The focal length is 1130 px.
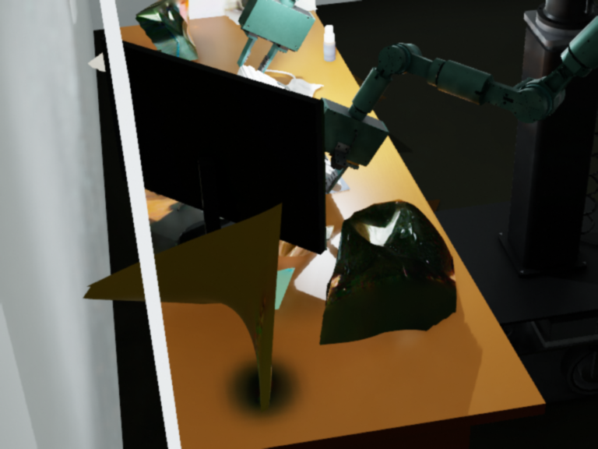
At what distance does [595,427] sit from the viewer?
2849 millimetres

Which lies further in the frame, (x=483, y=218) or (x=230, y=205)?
(x=483, y=218)

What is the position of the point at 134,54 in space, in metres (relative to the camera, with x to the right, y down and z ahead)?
(-0.315, -0.324, 2.161)

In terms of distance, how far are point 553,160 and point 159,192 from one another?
0.901 metres

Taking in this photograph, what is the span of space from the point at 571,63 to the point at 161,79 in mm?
761

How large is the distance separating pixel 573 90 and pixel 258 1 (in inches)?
28.38

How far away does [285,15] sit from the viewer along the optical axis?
2547mm

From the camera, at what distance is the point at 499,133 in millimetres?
4003

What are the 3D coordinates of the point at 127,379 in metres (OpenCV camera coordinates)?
(-0.465, 0.419, 3.055)

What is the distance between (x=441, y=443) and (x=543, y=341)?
2.727 ft

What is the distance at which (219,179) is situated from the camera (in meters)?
2.205

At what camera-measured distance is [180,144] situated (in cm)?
221.9

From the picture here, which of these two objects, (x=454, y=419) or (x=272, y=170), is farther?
(x=272, y=170)

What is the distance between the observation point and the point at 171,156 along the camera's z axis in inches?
88.69

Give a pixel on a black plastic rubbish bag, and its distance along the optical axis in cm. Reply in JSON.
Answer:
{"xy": [404, 264], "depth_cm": 210.6}

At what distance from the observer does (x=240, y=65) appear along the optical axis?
2.595m

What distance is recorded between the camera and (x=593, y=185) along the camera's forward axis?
371.8 centimetres

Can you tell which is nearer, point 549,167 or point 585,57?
point 585,57
